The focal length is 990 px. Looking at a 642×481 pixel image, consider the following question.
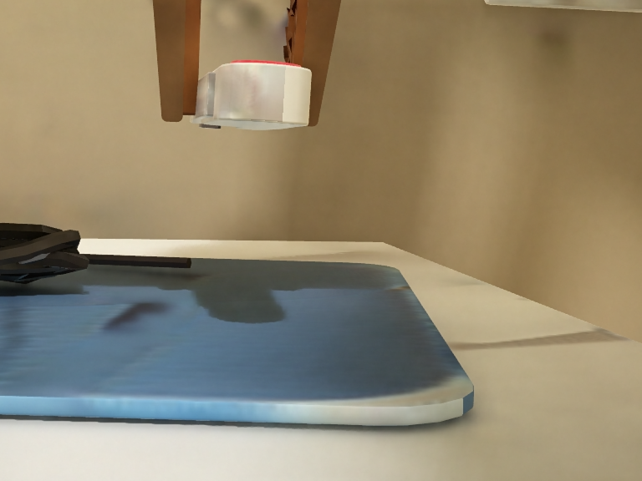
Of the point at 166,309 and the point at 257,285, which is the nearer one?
the point at 166,309

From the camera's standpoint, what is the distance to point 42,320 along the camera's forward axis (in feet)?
0.639

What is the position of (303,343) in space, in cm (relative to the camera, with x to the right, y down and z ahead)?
(-0.3, 1.9, 17.9)

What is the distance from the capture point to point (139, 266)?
287 millimetres

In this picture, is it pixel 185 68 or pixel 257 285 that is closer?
pixel 185 68

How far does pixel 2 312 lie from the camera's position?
202 millimetres

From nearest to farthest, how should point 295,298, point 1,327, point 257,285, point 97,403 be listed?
point 97,403 < point 1,327 < point 295,298 < point 257,285

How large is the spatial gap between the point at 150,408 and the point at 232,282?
12.4cm

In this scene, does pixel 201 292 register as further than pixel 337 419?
Yes

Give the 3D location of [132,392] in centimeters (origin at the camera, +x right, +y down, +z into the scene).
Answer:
(-2.7, 2.2, 13.9)

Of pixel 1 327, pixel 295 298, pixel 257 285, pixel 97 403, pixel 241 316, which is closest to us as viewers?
pixel 97 403

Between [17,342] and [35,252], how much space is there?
0.166 ft

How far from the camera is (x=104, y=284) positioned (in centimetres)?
24.8

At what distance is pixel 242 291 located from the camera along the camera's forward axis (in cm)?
24.4

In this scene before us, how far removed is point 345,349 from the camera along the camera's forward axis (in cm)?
17.5

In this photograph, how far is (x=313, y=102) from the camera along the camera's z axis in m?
0.205

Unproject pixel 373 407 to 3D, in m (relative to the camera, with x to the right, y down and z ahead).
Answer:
(0.007, 0.023, 0.136)

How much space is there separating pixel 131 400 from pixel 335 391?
0.029 metres

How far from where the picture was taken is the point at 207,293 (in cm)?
23.8

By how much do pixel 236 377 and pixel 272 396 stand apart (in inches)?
0.48

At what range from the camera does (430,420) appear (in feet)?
0.454

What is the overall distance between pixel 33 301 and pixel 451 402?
114 millimetres

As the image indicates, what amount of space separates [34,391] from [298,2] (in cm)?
9.5
